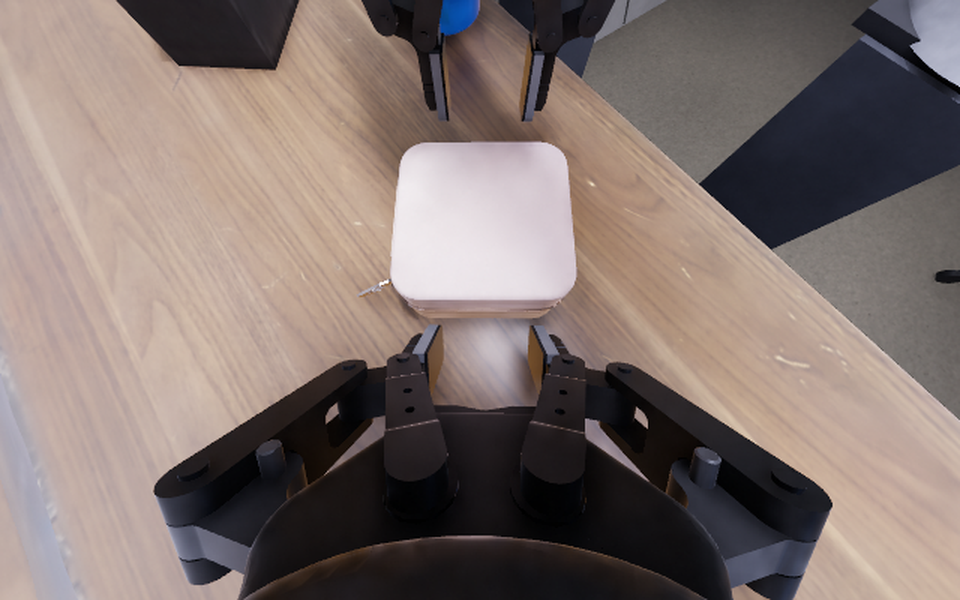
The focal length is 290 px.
Query: Tell me how wide the pink square box seen at (486, 230) is.
Result: 0.096 m
